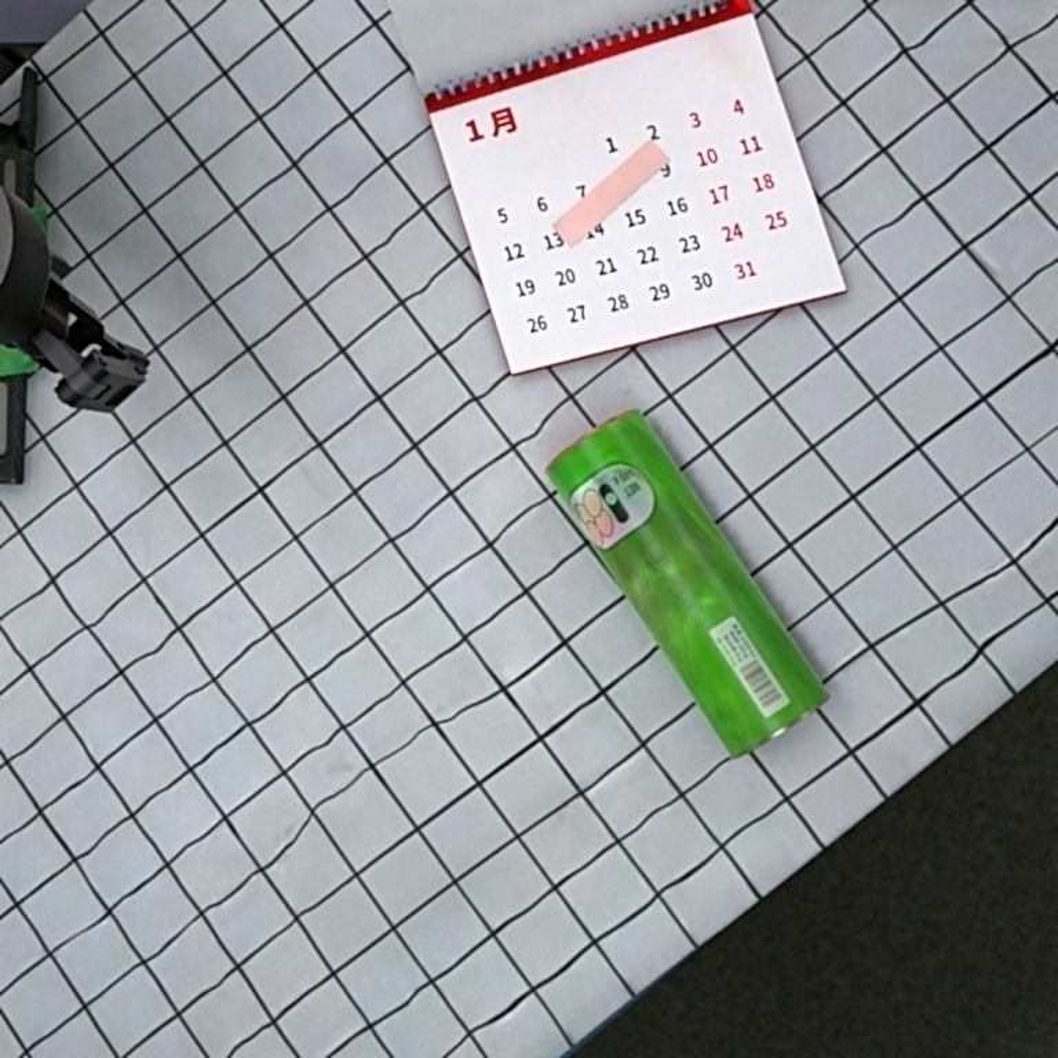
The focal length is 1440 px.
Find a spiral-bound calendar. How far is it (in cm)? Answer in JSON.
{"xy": [734, 204], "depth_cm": 85.1}
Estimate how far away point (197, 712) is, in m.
0.883
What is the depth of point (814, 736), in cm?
83.3
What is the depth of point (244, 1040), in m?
0.866
